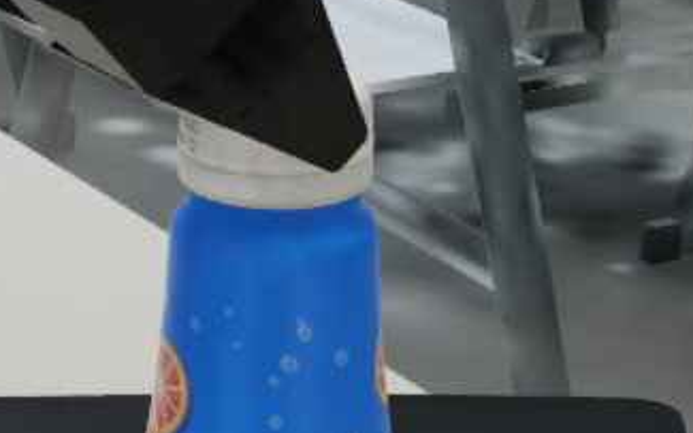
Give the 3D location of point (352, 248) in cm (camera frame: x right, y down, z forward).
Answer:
(0.1, 0.7, 59.1)

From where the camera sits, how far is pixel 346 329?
23.39 inches

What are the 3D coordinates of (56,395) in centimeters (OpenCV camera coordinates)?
(-9.8, 6.0, 95.4)

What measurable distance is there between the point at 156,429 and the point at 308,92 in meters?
0.107

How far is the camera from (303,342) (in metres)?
0.589

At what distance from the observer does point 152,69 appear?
0.465 meters

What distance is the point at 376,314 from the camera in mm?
604

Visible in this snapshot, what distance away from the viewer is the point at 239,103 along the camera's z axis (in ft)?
1.713

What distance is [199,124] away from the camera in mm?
583

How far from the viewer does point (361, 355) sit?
59.9 centimetres

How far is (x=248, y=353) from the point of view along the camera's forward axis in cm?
58.9

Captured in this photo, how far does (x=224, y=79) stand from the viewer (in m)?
0.516

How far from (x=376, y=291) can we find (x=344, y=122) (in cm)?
6.6

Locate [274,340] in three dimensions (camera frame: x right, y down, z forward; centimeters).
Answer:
(-1.5, 2.6, 58.8)
